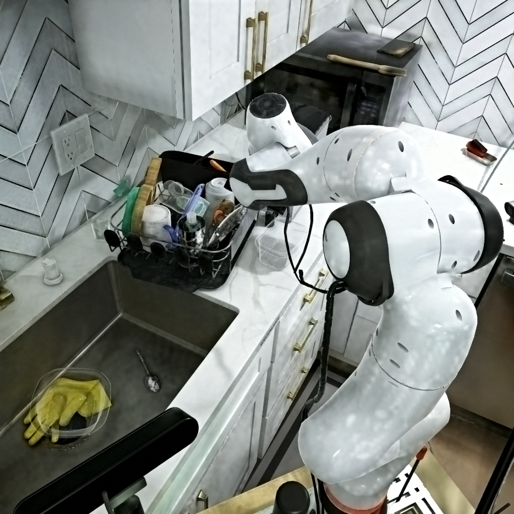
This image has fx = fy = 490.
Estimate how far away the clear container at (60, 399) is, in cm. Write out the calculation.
Actual size ~ 17.8 cm
Edge pixels: (31, 403), (110, 403)
Size in pixels = 110 - 31 = 79 px
Depth = focal length * actual size / size in pixels = 490 * 17.8 / 79 = 110.4 cm
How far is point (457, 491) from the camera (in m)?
1.08
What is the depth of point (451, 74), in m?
1.89
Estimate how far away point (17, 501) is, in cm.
105.8
